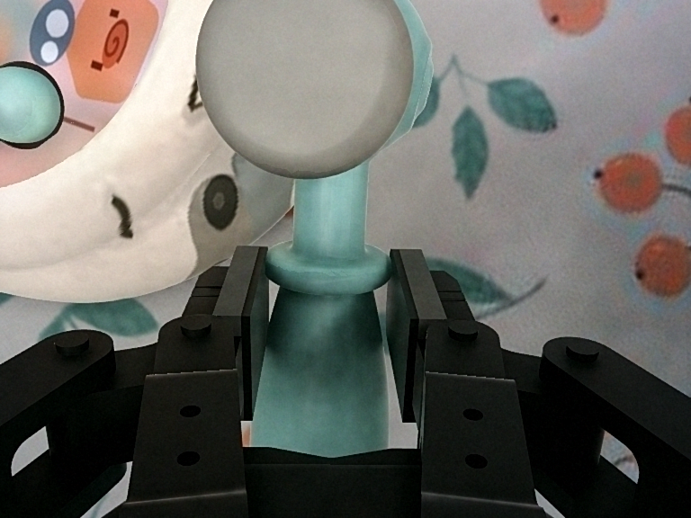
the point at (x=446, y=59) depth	243 mm
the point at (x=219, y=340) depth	111 mm
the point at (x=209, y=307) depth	133 mm
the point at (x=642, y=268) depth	251 mm
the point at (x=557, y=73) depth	241 mm
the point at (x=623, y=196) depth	247 mm
